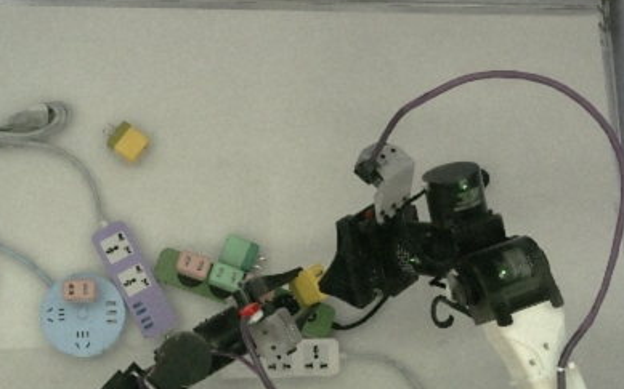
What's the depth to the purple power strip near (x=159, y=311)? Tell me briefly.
The camera is 1.17 m from the purple power strip near (x=159, y=311).
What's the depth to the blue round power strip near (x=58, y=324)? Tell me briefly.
The camera is 1.15 m from the blue round power strip near (x=58, y=324).
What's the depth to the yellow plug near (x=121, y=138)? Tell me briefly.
The camera is 1.22 m from the yellow plug near (x=121, y=138).
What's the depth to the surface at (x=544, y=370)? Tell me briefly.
The camera is 0.78 m from the surface at (x=544, y=370).
